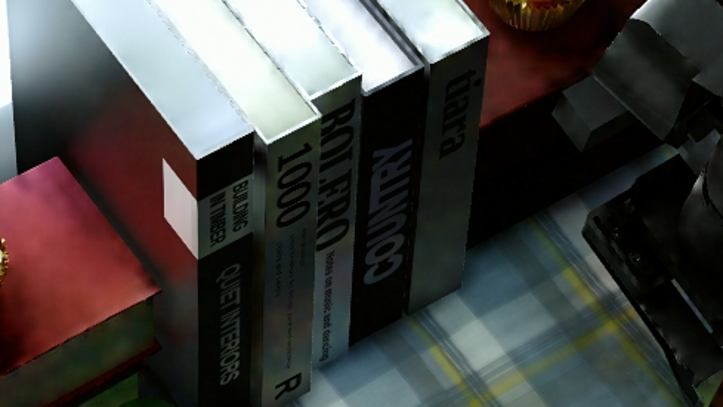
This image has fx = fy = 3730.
(1) What's the depth of the book seen at 210,39 in this frame?
a: 770 cm
b: 176 cm
c: 84 cm
d: 368 cm
Solution: b: 176 cm
(2) Is the surface at 586,178 at a shallower depth than the surface at 269,129?
a: Yes
b: No
Solution: b: No
(3) Using depth, how far is the surface at 269,129 from the book seen at 210,39?
a: 6 cm
b: 3 cm
c: 12 cm
d: 24 cm
Solution: a: 6 cm
(4) I'd like the distance from the camera to the surface at 110,2.
a: 177 cm
b: 325 cm
c: 97 cm
d: 596 cm
Solution: a: 177 cm
(5) Find the real distance, not the image one, between the surface at 142,241 and the surface at 110,2.
a: 14 cm
b: 28 cm
Solution: a: 14 cm
(6) The surface at 142,241 — depth?
a: 185 cm
b: 66 cm
c: 309 cm
d: 110 cm
Solution: a: 185 cm
